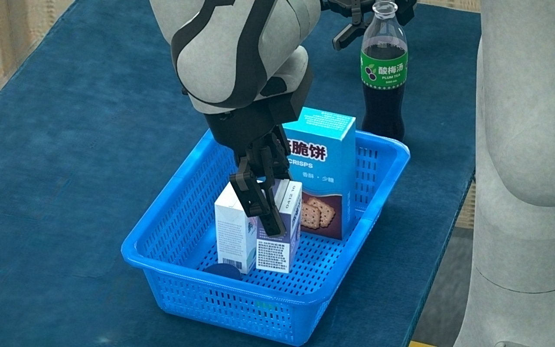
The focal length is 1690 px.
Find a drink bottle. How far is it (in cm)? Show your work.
Pixel: (385, 120)
Opposite edges: (361, 71), (407, 71)
Size in the image = 407 - 361 = 46 px
Actual size ≈ 6.2 cm
Depth = focal length × actual size / size in the image = 1690 × 6.2 / 46 = 227.8 cm
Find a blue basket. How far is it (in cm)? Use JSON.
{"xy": [176, 275], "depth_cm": 198.1}
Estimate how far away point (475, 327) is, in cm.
169.2
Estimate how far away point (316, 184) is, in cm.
214.5
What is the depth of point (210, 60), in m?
1.617
